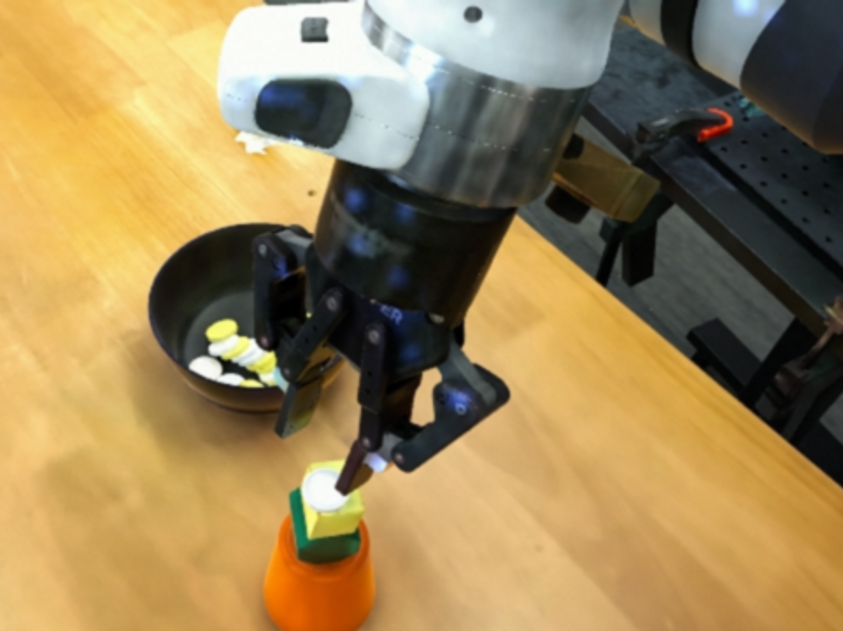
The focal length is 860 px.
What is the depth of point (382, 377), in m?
0.370
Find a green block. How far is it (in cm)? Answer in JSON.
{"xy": [344, 547], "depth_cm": 50.5}
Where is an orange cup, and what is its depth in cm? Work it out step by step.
Position in the image: (340, 591)
Edge pixels: (266, 574), (374, 585)
Apparent size = sqrt((374 - 266)^2 + (585 - 574)^2) = 109 px
Actual size: about 7.1 cm
Depth = focal length * actual size / apparent size = 860 * 7.1 / 109 = 56.0 cm
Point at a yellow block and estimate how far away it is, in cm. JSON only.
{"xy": [314, 530], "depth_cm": 47.9}
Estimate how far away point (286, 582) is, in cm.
53.4
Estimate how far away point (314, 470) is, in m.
0.479
